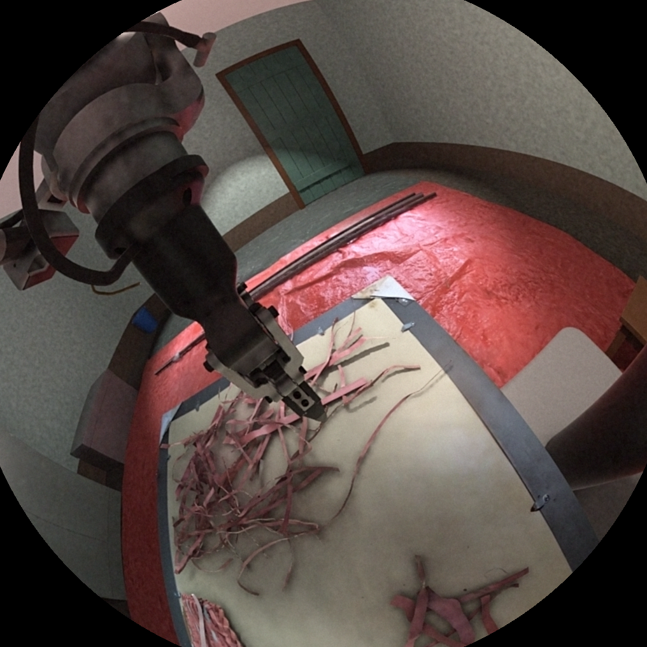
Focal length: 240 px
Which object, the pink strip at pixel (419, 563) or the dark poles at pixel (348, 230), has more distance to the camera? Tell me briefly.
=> The dark poles, by depth.
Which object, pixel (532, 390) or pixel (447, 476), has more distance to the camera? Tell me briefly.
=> Pixel (532, 390), by depth.
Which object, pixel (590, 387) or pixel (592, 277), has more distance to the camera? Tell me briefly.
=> Pixel (592, 277), by depth.
